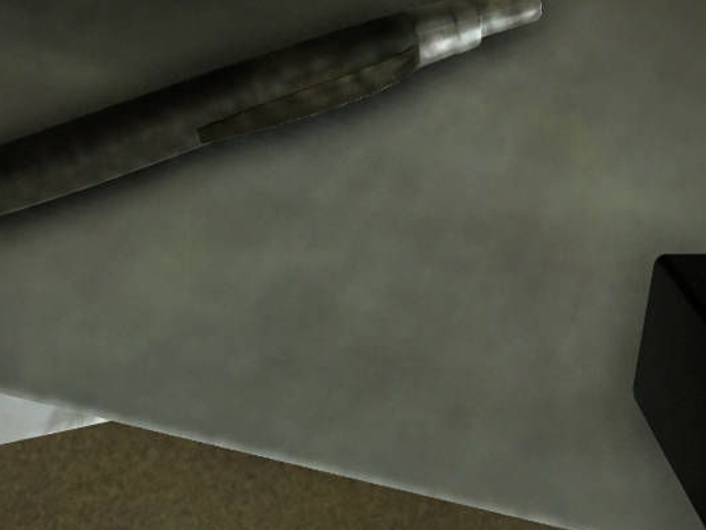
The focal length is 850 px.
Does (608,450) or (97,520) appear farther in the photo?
(97,520)

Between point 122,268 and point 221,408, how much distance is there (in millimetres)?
28

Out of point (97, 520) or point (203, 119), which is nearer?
point (203, 119)

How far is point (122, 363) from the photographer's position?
137 millimetres

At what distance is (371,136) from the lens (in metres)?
0.144

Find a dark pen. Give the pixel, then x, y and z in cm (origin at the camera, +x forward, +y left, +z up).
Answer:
(346, 54), at (13.4, 0.1, 3.4)

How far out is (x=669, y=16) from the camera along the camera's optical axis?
149mm

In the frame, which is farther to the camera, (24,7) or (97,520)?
(97,520)

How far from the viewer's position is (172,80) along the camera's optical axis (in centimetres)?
14.4

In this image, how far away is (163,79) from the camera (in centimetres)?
14.4

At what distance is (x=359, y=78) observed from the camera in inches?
5.24

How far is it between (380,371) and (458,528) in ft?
2.335

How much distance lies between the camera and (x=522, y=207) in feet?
0.470

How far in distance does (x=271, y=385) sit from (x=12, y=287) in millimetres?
46

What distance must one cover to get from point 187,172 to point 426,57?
0.044m

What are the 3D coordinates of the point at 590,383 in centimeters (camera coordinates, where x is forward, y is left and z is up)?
(14.0, -3.9, -1.9)

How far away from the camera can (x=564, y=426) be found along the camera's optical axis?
13.9cm

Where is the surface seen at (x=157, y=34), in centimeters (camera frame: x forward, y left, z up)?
(14.5, 3.4, 4.0)
